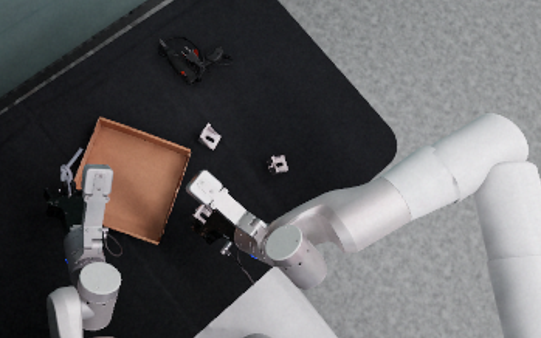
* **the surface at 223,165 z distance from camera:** 1078mm
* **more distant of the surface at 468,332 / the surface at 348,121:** the surface at 468,332
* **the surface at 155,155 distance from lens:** 1036mm
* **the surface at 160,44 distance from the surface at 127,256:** 465mm
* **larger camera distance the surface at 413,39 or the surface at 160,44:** the surface at 413,39
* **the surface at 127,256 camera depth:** 989mm
